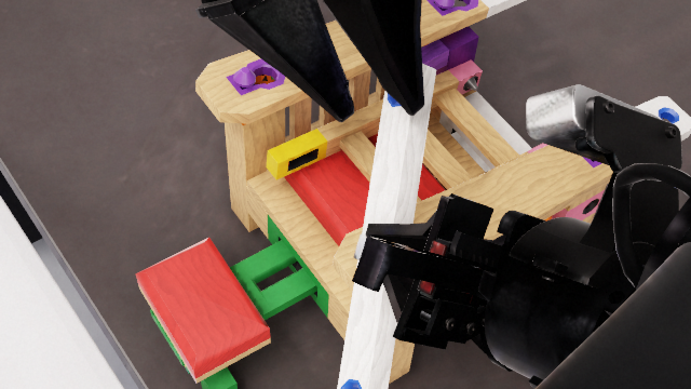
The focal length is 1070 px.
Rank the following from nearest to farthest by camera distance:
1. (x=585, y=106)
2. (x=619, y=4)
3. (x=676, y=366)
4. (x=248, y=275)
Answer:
(x=676, y=366) < (x=585, y=106) < (x=248, y=275) < (x=619, y=4)

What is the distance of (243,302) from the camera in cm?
62.4

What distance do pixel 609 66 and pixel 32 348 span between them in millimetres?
476

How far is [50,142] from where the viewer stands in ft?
2.515

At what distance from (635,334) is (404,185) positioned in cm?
26.8

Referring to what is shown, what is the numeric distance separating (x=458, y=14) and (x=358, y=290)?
0.258m

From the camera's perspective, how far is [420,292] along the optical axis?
421 mm

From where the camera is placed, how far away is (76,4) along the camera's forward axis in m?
0.846

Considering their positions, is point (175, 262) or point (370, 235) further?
point (175, 262)

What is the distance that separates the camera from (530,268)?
0.405m

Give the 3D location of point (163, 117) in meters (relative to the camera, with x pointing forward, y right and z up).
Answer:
(0.784, -0.134, 0.057)

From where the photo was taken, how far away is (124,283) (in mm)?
702

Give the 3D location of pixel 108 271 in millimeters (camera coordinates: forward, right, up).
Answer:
(706, -157, -51)

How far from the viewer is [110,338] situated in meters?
0.688

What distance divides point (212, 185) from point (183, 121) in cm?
6.2

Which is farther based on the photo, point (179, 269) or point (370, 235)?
point (179, 269)

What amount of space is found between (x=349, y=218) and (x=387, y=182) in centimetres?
14.6

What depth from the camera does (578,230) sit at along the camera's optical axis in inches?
15.86

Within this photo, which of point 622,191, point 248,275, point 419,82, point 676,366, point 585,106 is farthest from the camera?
point 248,275

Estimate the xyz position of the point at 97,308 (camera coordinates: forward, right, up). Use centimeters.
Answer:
(69.0, -16.0, -7.4)

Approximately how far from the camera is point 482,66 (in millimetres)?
825

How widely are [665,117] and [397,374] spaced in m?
0.230

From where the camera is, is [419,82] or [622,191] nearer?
[622,191]
